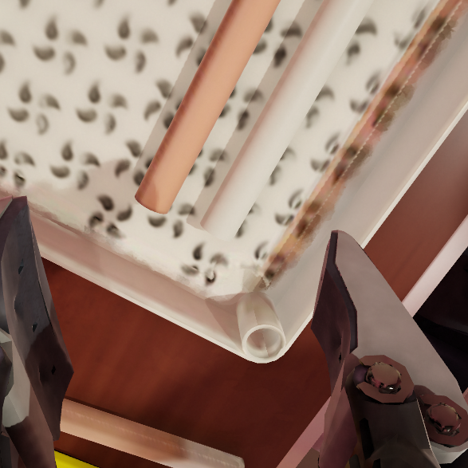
fingertip distance (the white pipe @ 269,130): 0.08 metres
the spot at pixel 296,215 lateral offset from the gripper axis: 0.05 metres to the right
tool tip to the spot at pixel 326,181 along axis: 0.08 metres
forward gap from the fingertips along the gripper's pointing direction to the spot at pixel 296,215: 0.07 metres
the spot at pixel 326,181 side relative to gripper (left/right): right
